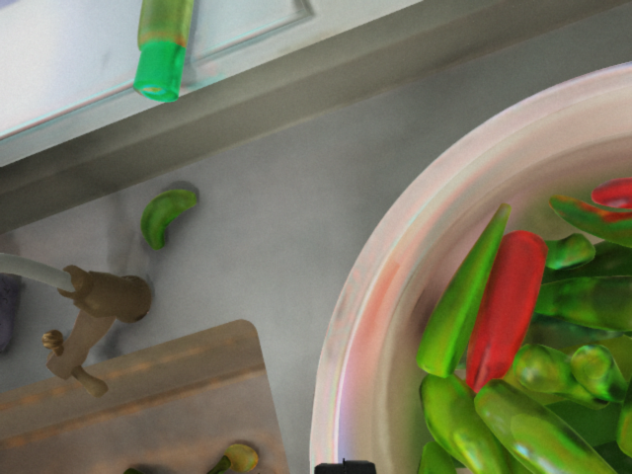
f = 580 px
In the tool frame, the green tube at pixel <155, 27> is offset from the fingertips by 8 cm left, 12 cm up and 17 cm forward.
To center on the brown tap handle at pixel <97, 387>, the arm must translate left.
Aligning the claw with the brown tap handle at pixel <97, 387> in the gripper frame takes 13 cm left and 7 cm down.
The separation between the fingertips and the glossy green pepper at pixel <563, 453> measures 10 cm.
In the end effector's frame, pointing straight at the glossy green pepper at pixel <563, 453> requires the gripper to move down.
